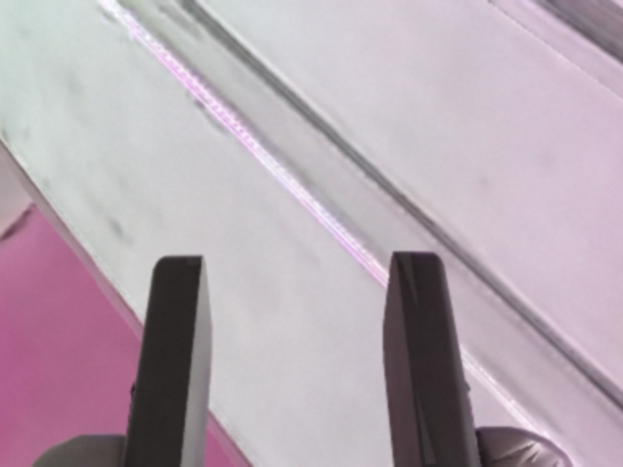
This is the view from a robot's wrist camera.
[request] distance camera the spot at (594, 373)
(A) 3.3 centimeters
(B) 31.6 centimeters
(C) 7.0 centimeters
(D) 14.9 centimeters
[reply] (B)
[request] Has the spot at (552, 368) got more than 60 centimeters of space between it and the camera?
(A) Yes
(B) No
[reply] (B)
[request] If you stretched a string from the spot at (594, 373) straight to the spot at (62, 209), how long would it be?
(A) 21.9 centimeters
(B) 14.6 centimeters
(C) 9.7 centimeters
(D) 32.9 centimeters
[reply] (A)
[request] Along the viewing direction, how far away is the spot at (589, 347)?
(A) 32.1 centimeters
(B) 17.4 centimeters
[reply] (A)
